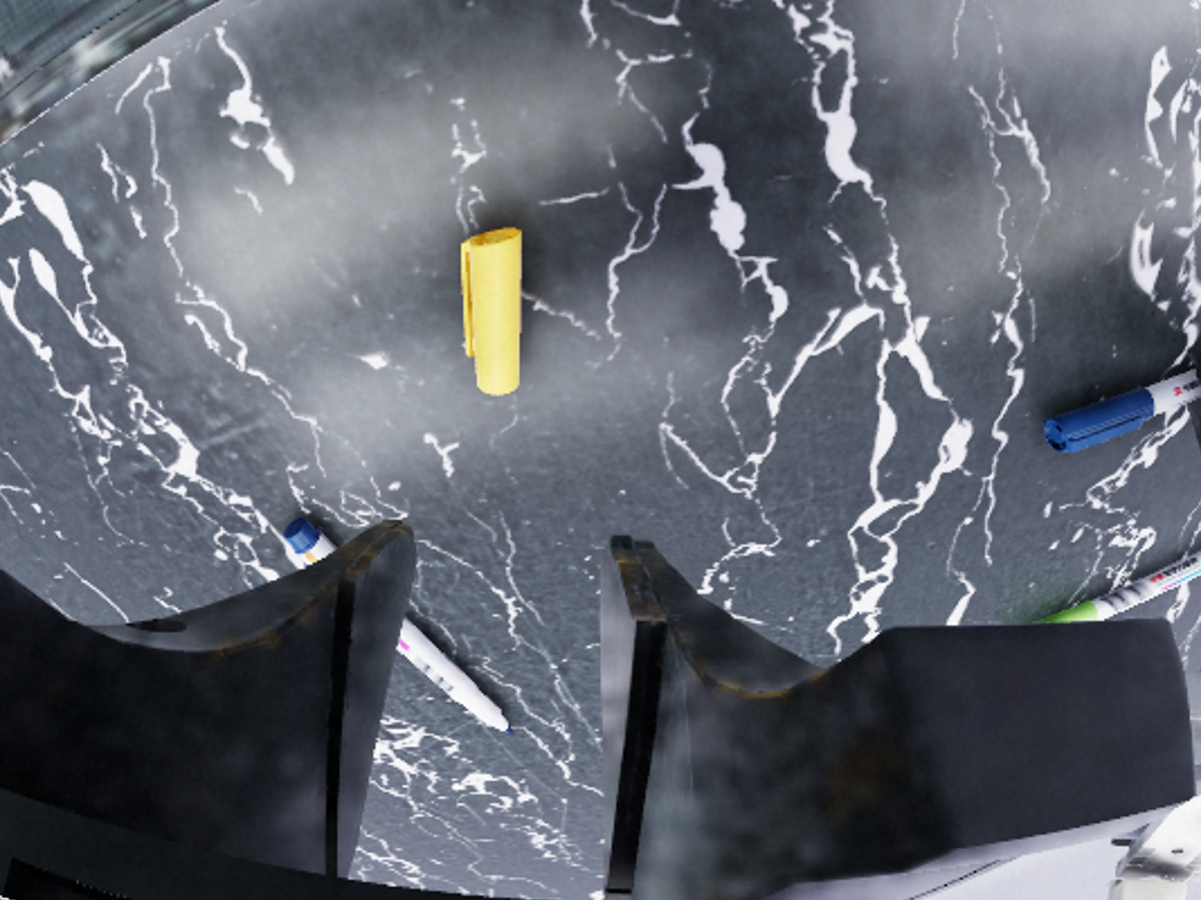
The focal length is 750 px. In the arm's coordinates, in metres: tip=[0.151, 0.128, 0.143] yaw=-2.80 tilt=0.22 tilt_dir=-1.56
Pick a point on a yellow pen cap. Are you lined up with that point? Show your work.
Yellow pen cap: pixel (493, 322)
Where the gripper would land: (519, 345)
Gap right in the image ≈ -0.006 m
Gap up in the image ≈ 0.013 m
Image right, in the arm's axes = (cos(yaw), sin(yaw)) = (cos(-2.80), sin(-2.80)) = (-0.942, -0.335)
Image up, in the arm's axes = (-sin(yaw), cos(yaw)) = (0.335, -0.942)
Move = gap right × image right + gap up × image up = -0.006 × (-0.942, -0.335) + 0.013 × (0.335, -0.942) = (0.010, -0.010) m
New position = tip + move = (0.151, 0.128) + (0.010, -0.010) = (0.161, 0.118) m
Length of the move = √(0.010² + (-0.010)²) = 0.014 m
Lined up (within 0.02 m)? 0.014 < 0.02, so yes
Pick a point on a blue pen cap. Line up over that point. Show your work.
Blue pen cap: pixel (1082, 433)
Where the gripper would land: (519, 345)
Gap right in the image ≈ 0.178 m
Gap up in the image ≈ -0.015 m
Image right, in the arm's axes = (cos(yaw), sin(yaw)) = (cos(-2.80), sin(-2.80)) = (-0.942, -0.335)
Image up, in the arm's axes = (-sin(yaw), cos(yaw)) = (0.335, -0.942)
Move = gap right × image right + gap up × image up = 0.178 × (-0.942, -0.335) + (-0.015) × (0.335, -0.942) = (-0.173, -0.046) m
New position = tip + move = (0.151, 0.128) + (-0.173, -0.046) = (-0.022, 0.082) m
Length of the move = √((-0.173)² + (-0.046)²) = 0.179 m
Already lined up (within 0.02 m)? 0.179 ≥ 0.02, so no
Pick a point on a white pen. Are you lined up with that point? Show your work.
White pen: pixel (1157, 583)
Where the gripper would land: (519, 345)
Gap right in the image ≈ 0.285 m
Gap up in the image ≈ -0.098 m
Image right, in the arm's axes = (cos(yaw), sin(yaw)) = (cos(-2.80), sin(-2.80)) = (-0.942, -0.335)
Image up, in the arm's axes = (-sin(yaw), cos(yaw)) = (0.335, -0.942)
Move = gap right × image right + gap up × image up = 0.285 × (-0.942, -0.335) + (-0.098) × (0.335, -0.942) = (-0.301, -0.003) m
New position = tip + move = (0.151, 0.128) + (-0.301, -0.003) = (-0.150, 0.125) m
Length of the move = √((-0.301)² + (-0.003)²) = 0.301 m
Lined up (within 0.02 m)? 0.301 ≥ 0.02, so no
